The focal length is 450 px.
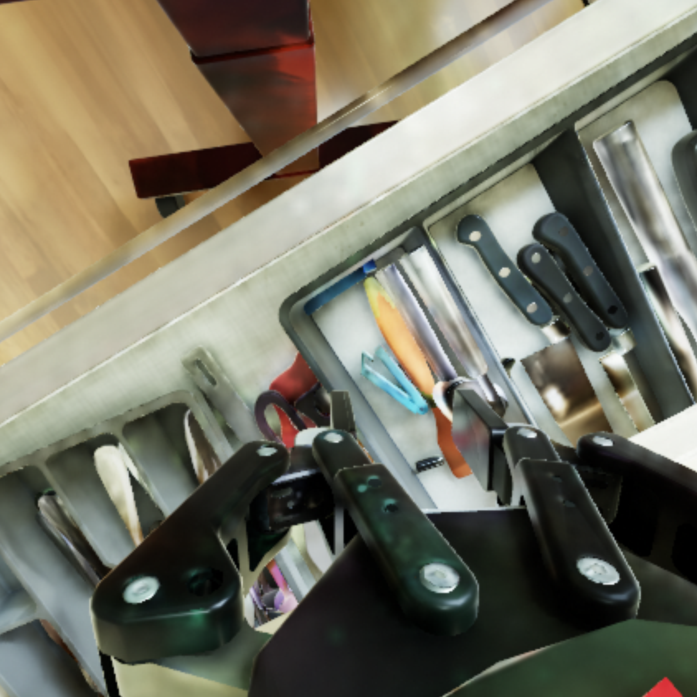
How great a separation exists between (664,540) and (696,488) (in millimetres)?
15

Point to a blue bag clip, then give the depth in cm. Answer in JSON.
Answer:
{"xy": [384, 384], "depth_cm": 33.2}

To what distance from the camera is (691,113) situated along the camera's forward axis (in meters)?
0.312

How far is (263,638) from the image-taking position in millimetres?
74

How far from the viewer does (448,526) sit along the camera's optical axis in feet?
0.303

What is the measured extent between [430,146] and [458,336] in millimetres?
155

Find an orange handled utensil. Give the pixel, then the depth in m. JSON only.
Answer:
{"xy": [397, 332], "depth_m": 0.324}

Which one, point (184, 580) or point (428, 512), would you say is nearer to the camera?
point (184, 580)

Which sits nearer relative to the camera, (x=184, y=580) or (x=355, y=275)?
(x=184, y=580)

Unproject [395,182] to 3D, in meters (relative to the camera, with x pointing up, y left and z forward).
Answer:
(0.064, -0.018, 0.173)

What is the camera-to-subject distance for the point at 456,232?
12.31 inches

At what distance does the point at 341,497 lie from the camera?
0.099 m

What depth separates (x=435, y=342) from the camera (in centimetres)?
32.9

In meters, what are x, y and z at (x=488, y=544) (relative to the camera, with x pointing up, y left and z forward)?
(-0.038, -0.027, 0.087)

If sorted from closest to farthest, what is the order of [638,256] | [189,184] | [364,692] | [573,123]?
[364,692]
[573,123]
[638,256]
[189,184]

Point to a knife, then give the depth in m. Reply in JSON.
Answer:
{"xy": [550, 237], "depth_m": 0.315}

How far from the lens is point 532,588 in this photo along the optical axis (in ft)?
0.251

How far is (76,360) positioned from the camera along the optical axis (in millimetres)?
183

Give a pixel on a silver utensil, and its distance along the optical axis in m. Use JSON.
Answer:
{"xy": [474, 362], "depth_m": 0.310}

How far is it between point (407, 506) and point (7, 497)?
0.391 meters

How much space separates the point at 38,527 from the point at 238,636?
386 mm
